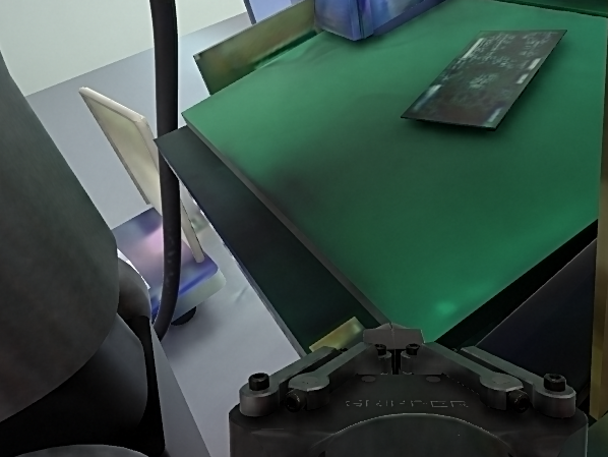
alignment move for the dark circuit board at (x=495, y=80)?
A. left by 11.4 centimetres / up by 18.5 centimetres B. left by 11.4 centimetres / down by 18.5 centimetres C. right by 11.4 centimetres / down by 18.5 centimetres D. right by 11.4 centimetres / up by 18.5 centimetres
Answer: D
What's the spacing between the jaw tips and the spot at pixel (x=476, y=184)?
A. 11.3 centimetres B. 17.2 centimetres C. 7.4 centimetres
Answer: B
Lateral shift needed to align the end effector with the spot at pixel (x=350, y=128)?
A. left by 3.2 centimetres B. right by 3.2 centimetres
Answer: A
The spot at pixel (x=370, y=115), left of the hand or right of it?
A. left B. right
Answer: A
How far must the jaws travel forward to reach the level of the dark circuit board at (x=495, y=80)?
A. 35.0 centimetres B. 22.2 centimetres C. 14.1 centimetres
Answer: B
